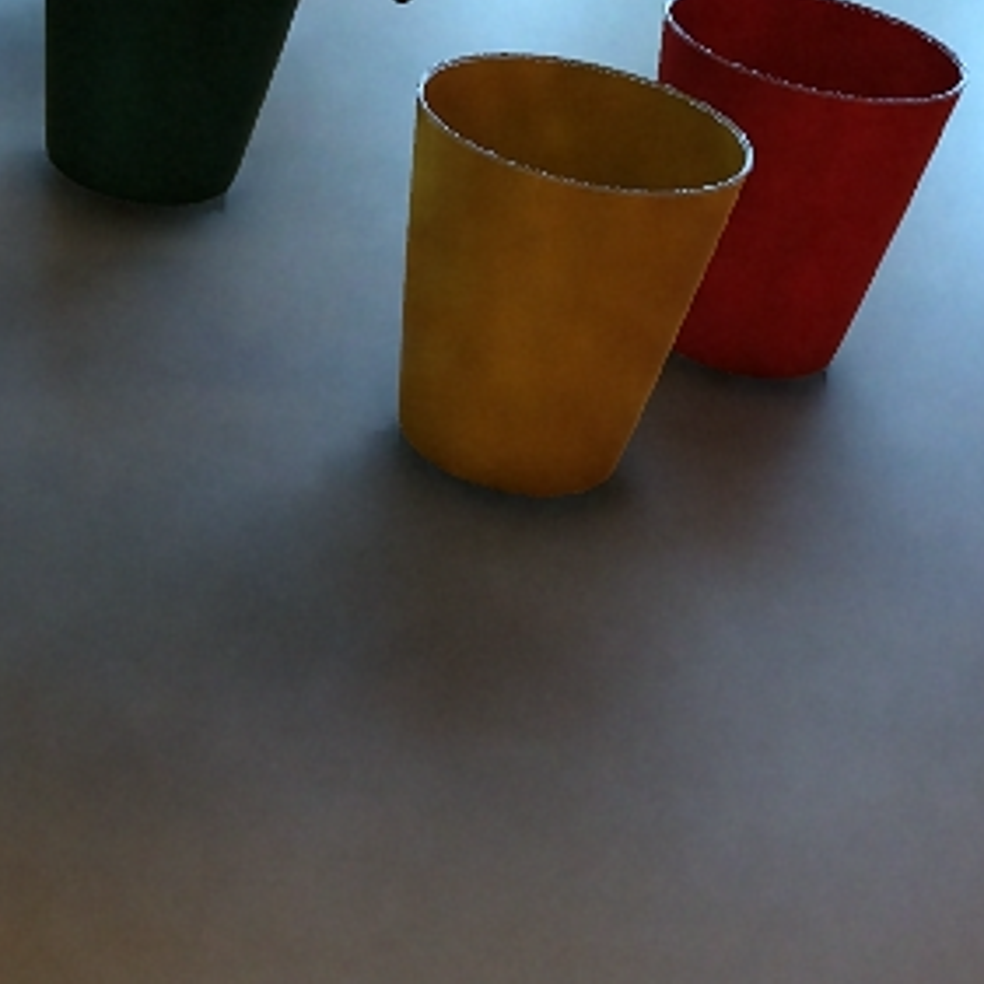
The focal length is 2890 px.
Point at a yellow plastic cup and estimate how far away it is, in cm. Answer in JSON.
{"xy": [516, 201], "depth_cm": 63.3}
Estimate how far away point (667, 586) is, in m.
0.649
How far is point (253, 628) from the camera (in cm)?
60.6
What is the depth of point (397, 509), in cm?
66.1
